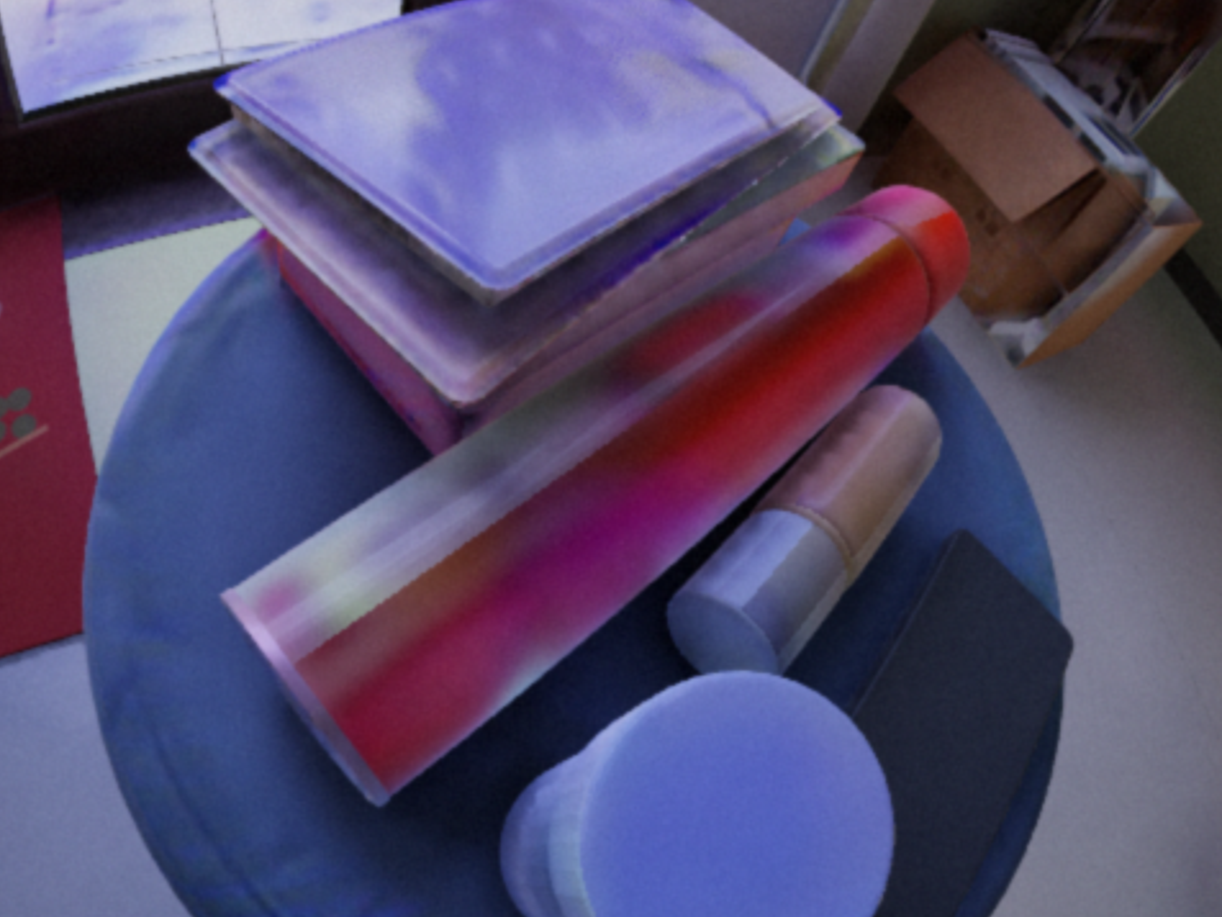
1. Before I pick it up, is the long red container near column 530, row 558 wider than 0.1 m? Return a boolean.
False
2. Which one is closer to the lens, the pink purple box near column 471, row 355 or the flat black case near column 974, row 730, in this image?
Closer: the pink purple box
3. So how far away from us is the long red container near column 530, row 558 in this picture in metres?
About 0.143 m.
